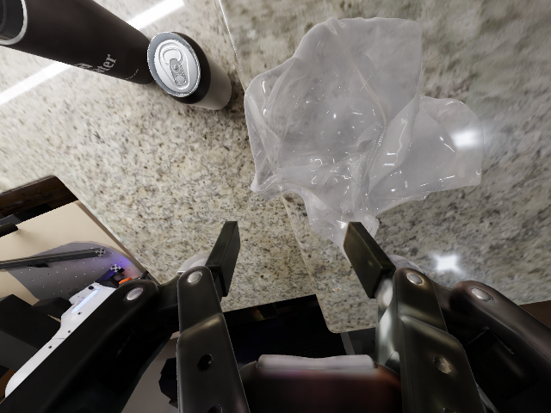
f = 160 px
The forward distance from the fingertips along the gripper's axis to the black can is 13.5cm.
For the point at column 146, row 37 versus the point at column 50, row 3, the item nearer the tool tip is the point at column 50, row 3.
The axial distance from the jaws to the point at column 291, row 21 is 13.6cm.
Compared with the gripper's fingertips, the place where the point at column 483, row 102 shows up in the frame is higher.
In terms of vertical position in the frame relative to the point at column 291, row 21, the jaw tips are further down.
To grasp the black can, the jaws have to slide left.
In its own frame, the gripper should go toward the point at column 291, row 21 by 0.5cm to the right and 15.2cm up.
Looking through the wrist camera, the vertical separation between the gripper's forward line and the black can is 11.1cm up.
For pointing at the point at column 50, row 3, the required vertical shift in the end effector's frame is up.
